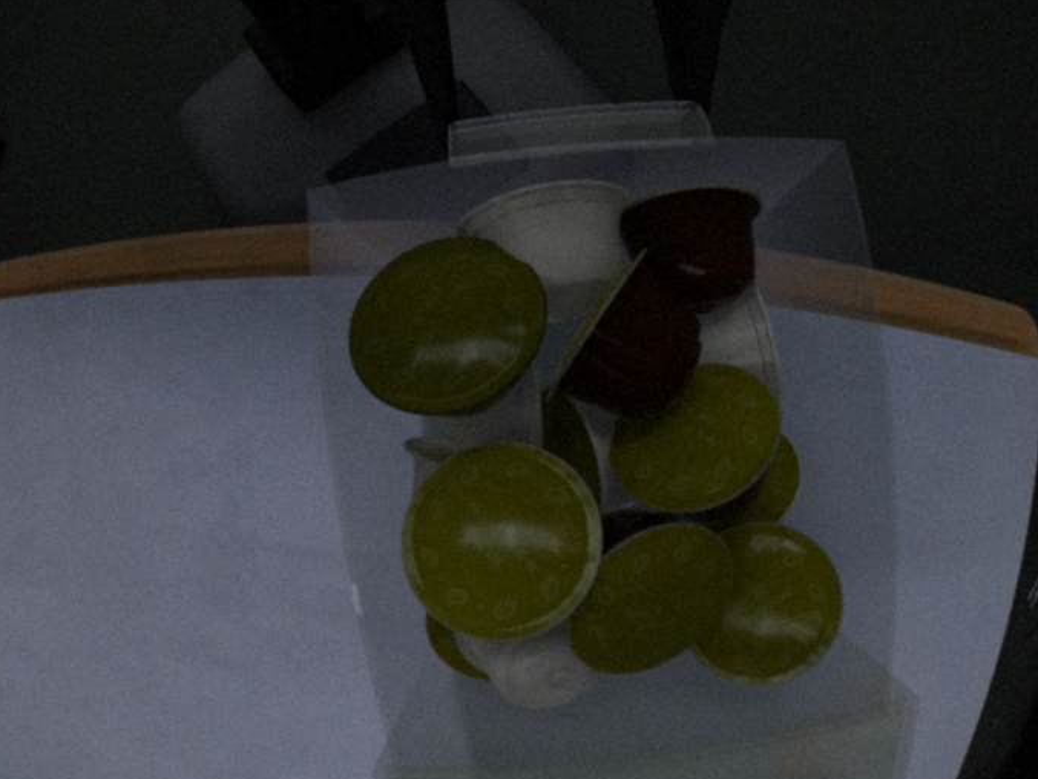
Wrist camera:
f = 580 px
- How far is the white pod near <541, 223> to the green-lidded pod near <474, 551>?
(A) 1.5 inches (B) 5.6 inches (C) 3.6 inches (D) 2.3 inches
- C
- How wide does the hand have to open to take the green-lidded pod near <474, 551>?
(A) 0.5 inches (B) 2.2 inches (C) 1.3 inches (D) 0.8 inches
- B
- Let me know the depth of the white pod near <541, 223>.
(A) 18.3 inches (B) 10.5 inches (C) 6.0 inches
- C
